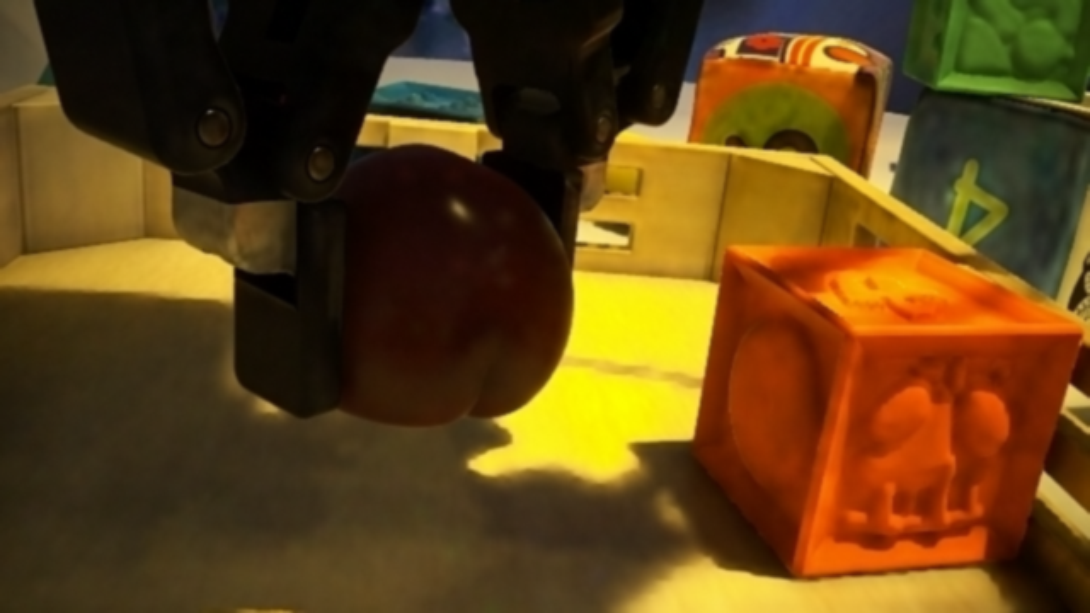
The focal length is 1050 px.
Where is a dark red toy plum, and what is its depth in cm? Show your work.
Location: (431, 293)
Endpoints: (449, 149), (457, 420)
Size in pixels = √((457 − 449)² + (420 − 149)²) = 271 px
Real size ≈ 4.7 cm
Distance from the camera = focal length × real size ÷ size in pixels = 1050 × 4.7 ÷ 271 = 18.2 cm
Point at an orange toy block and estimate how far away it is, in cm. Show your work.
Location: (891, 469)
Endpoints: (703, 386), (1050, 444)
Size in pixels = √((1050 − 703)² + (444 − 386)²) = 352 px
Real size ≈ 7.3 cm
Distance from the camera = focal length × real size ÷ size in pixels = 1050 × 7.3 ÷ 352 = 21.8 cm
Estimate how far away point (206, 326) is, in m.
0.298
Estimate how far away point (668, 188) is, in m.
0.375
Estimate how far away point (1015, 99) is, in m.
0.370
